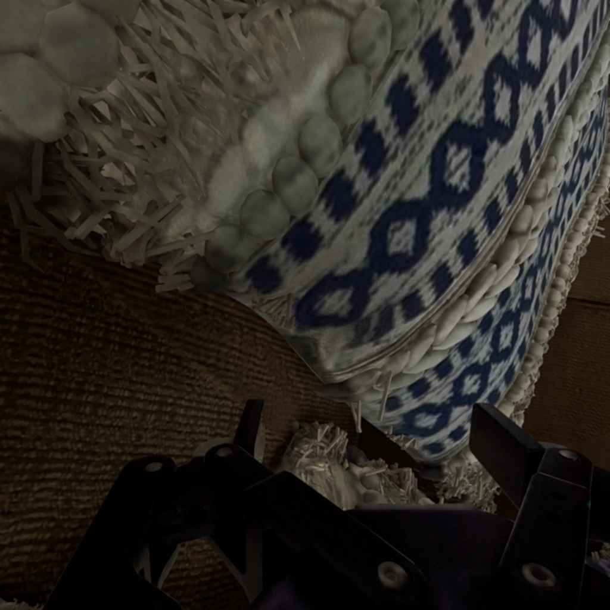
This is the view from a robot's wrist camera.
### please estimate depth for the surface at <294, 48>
About 0.101 metres.

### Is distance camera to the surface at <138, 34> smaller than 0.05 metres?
No.

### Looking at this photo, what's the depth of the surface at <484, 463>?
About 0.141 metres.

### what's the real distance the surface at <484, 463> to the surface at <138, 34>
About 0.169 metres.

